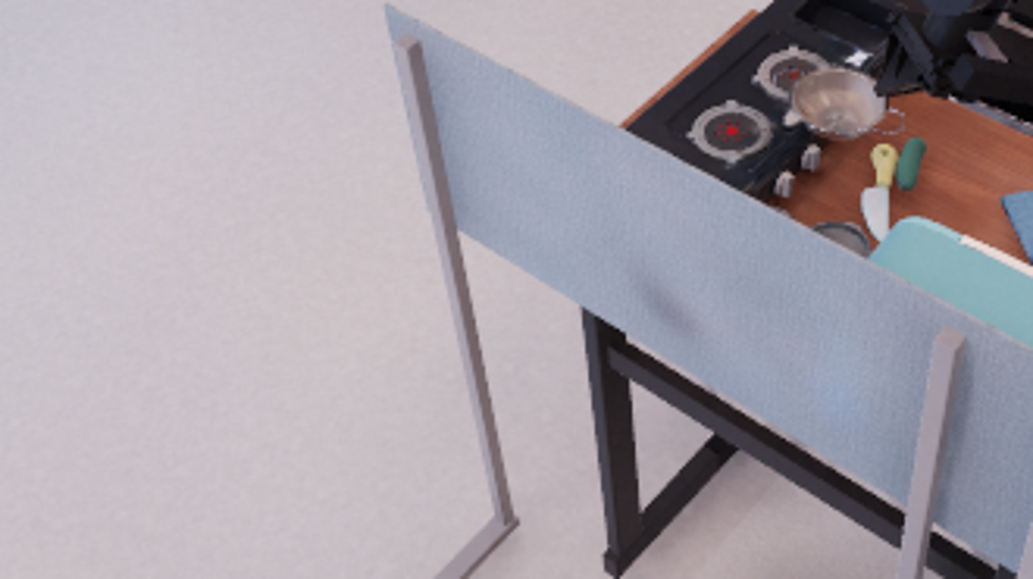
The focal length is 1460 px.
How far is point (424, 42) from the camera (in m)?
1.44
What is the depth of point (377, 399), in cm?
223.9
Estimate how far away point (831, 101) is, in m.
1.49
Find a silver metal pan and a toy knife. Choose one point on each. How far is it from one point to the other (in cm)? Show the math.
Silver metal pan: at (837, 98), depth ≈ 149.4 cm
Toy knife: at (878, 223), depth ≈ 147.8 cm
Offset in the image plane ≈ 13.3 cm
Depth offset = 149.4 − 147.8 = 1.6 cm
Total distance = √(offset in the image plane² + depth offset²) = √(13.3² + 1.6²) = 13.4 cm
